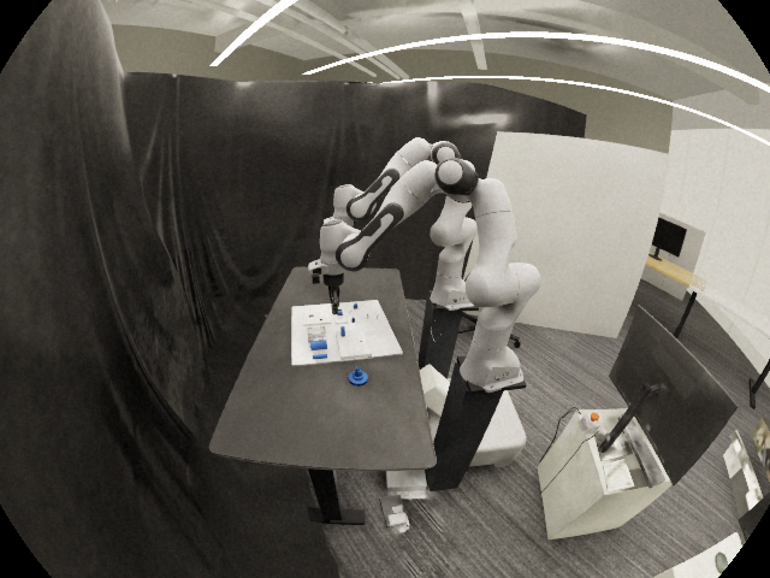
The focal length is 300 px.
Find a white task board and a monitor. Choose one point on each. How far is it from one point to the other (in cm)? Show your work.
White task board: at (307, 329), depth: about 113.9 cm
Monitor: at (652, 370), depth: about 75.4 cm
Offset across the image: about 125.5 cm
Depth offset = 113.9 - 75.4 = 38.5 cm
Straight-line distance = sqrt(offset across the image^2 + depth offset^2) = sqrt(125.5^2 + 38.5^2) = 131.3 cm
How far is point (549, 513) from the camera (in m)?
1.005
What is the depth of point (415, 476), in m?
1.266
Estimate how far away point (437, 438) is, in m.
1.186
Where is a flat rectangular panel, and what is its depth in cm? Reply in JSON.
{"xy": [614, 479], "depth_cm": 73.1}
